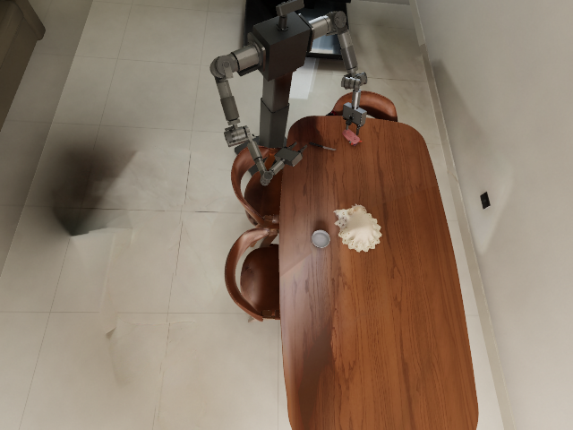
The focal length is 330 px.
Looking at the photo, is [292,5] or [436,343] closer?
[292,5]

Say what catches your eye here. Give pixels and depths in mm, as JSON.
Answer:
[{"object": "brown chair", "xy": [252, 299], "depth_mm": 2086}, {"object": "white lace cloth", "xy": [365, 233], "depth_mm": 1961}]

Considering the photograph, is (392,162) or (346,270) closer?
(346,270)

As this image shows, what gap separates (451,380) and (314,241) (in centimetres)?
103.0

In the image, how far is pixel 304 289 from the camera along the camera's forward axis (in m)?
1.874

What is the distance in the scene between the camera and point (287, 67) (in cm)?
201.2

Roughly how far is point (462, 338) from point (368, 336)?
0.537 meters

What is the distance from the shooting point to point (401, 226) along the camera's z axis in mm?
2089

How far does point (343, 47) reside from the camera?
205.3cm

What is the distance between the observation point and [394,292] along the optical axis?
1918mm

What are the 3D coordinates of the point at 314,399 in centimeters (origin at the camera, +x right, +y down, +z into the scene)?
(14.1, 92.2, 166.3)

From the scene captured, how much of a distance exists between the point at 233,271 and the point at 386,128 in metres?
1.471

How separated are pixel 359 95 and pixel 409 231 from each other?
879mm

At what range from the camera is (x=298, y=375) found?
1.699m

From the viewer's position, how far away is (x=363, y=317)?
6.053 ft

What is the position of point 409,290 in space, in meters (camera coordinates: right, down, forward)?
(0.713, 0.438, 1.931)

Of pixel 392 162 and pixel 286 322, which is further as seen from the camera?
pixel 392 162

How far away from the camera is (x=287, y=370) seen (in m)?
1.704
